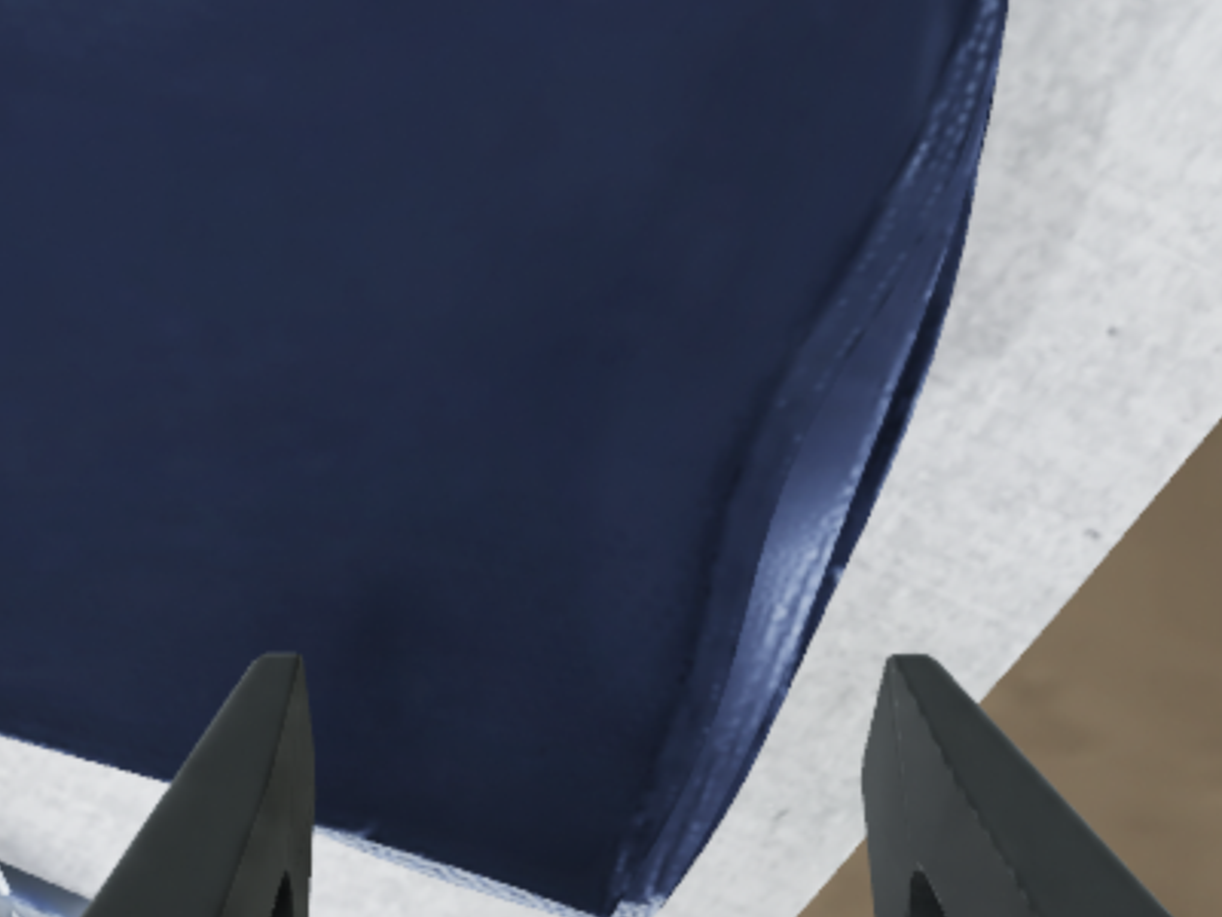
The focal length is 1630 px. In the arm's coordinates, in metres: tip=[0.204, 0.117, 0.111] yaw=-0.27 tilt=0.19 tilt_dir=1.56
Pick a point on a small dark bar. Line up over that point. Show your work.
Small dark bar: at (53, 906)
Going straight down, the gripper lands at: (592, 528)
Offset right in the picture ~ -0.082 m
Offset up in the picture ~ -0.115 m
Picture right, in the arm's axes = (cos(yaw), sin(yaw)) = (cos(-0.27), sin(-0.27)) = (0.964, -0.267)
Picture up, in the arm's axes = (-sin(yaw), cos(yaw)) = (0.267, 0.964)
Move = offset right * picture right + offset up * picture up = -0.082 * (0.964, -0.267) + (-0.115) * (0.267, 0.964) = (-0.110, -0.089) m
Goal = tip + move = (0.204, 0.117) + (-0.110, -0.089) = (0.094, 0.028) m
Distance to move = sqrt((-0.110)**2 + (-0.089)**2) = 0.141 m
Already lined up (within 0.02 m)? 0.141 >= 0.02, so no
